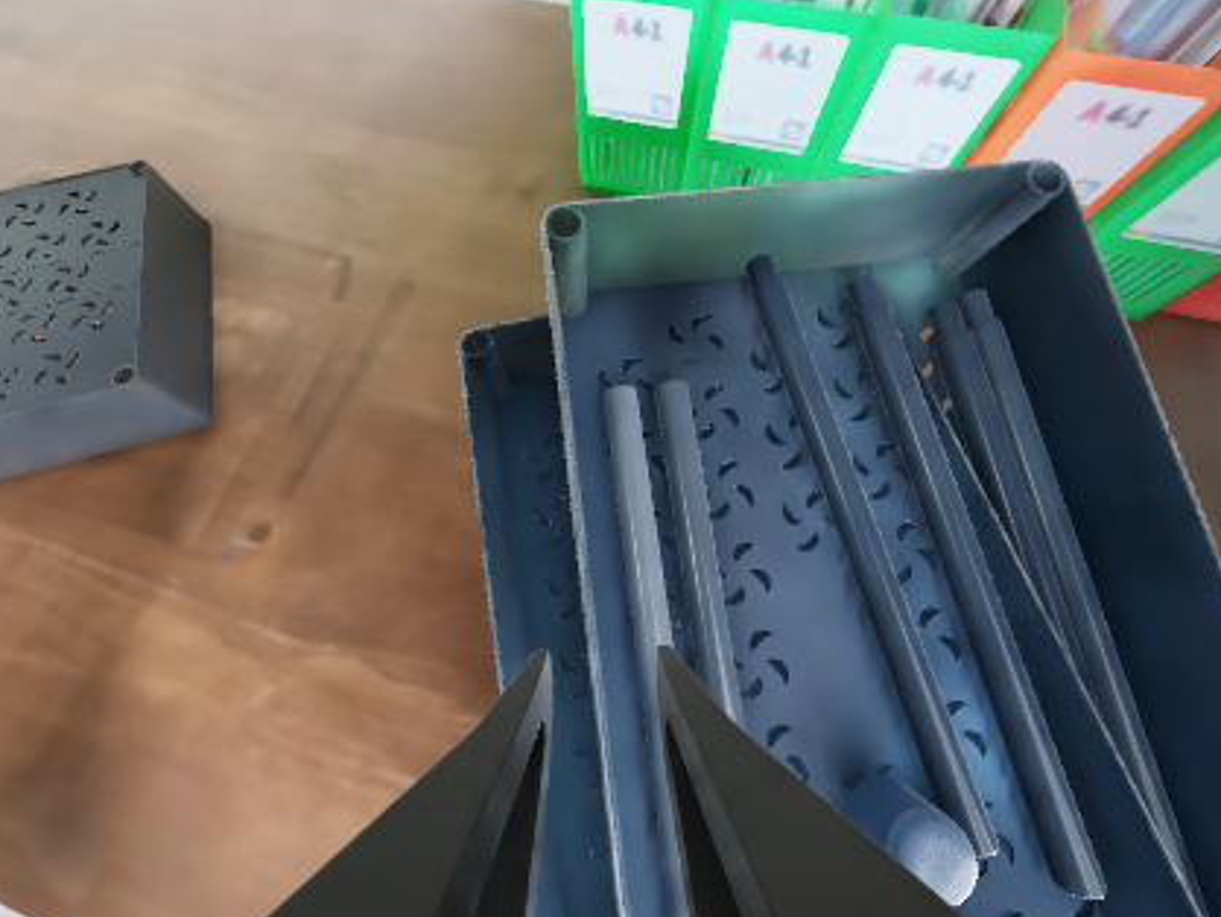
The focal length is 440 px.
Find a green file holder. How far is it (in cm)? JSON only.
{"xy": [921, 77], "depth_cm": 27.5}
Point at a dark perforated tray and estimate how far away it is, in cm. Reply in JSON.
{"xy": [153, 305], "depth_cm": 32.1}
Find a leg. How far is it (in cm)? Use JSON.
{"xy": [687, 480], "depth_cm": 19.5}
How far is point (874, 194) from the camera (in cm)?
19.2
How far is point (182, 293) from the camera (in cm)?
35.2
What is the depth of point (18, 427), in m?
0.29
